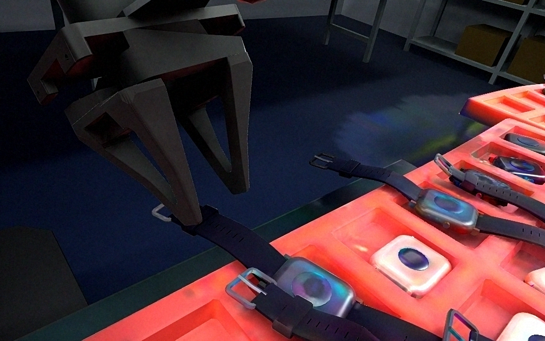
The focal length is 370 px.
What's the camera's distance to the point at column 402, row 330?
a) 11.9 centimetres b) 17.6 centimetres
b
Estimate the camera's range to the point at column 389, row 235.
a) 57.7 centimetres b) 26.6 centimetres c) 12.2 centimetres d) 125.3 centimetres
b
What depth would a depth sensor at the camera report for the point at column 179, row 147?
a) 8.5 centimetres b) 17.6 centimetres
b
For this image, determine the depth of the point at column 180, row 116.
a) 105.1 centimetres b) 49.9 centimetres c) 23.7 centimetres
c
